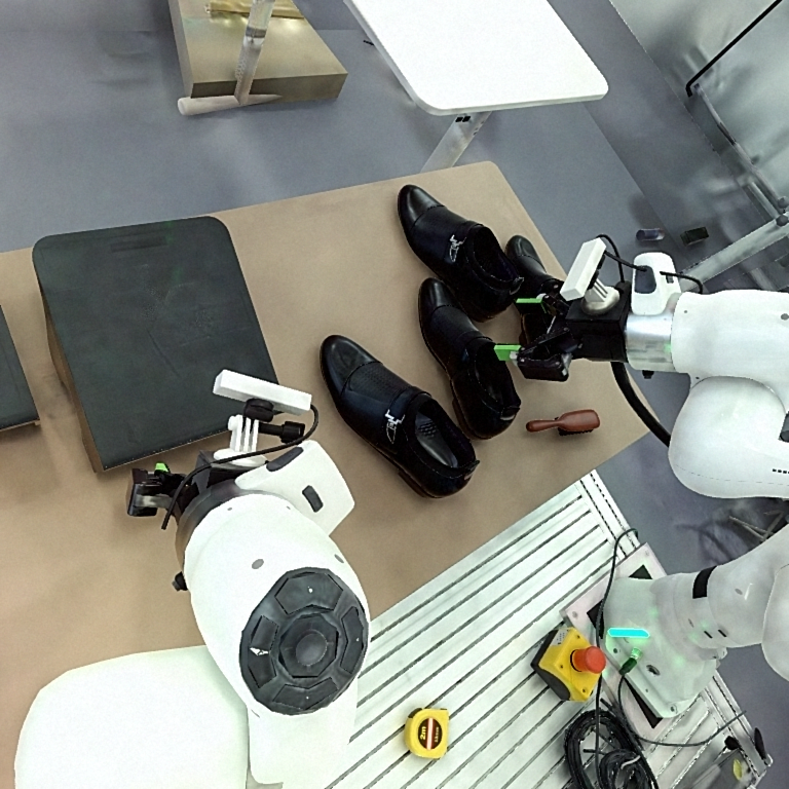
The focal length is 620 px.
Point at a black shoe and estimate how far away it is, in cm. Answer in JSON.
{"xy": [396, 412], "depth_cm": 79.8}
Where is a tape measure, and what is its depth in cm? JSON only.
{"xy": [422, 733], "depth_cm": 83.5}
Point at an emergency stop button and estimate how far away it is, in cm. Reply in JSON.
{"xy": [560, 666], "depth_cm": 92.2}
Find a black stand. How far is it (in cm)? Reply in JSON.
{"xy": [188, 296], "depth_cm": 70.9}
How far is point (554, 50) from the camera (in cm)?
151.1
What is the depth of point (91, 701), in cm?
32.0
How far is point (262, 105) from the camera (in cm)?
223.0
